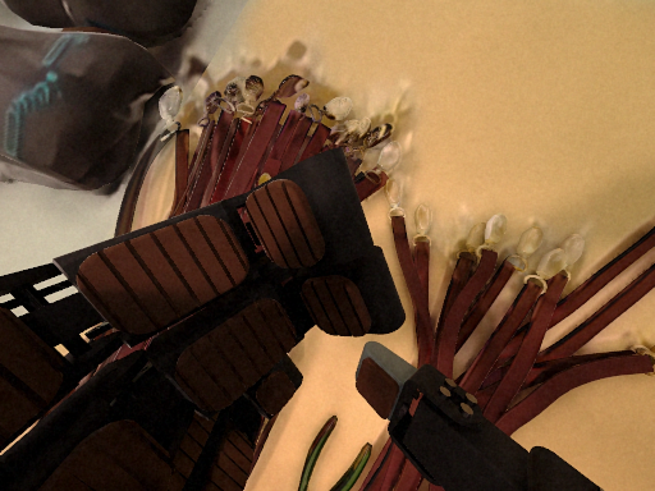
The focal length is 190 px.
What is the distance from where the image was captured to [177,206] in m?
0.267

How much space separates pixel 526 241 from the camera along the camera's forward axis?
21.3cm

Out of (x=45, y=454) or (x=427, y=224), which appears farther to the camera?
(x=427, y=224)

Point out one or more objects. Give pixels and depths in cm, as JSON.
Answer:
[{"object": "long maroon strap", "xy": [457, 316], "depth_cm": 20.7}]

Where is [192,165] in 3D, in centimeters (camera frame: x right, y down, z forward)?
(-20.2, -12.0, 28.4)

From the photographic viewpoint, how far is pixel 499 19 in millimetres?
258

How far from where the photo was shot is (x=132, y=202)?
25.7 cm

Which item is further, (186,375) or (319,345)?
(319,345)

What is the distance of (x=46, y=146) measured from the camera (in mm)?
241

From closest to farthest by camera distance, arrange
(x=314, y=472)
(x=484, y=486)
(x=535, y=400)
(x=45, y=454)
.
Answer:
(x=45, y=454) < (x=484, y=486) < (x=535, y=400) < (x=314, y=472)

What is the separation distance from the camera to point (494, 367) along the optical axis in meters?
0.203

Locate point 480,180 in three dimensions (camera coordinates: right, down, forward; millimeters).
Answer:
(189, -80, 235)

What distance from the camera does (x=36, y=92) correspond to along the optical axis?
24.7 cm

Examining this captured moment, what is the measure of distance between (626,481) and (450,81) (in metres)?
0.471

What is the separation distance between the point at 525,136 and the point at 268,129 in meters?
0.319

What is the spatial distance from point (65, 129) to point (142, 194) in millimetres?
99

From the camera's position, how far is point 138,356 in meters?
0.044

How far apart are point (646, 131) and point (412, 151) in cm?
25.7
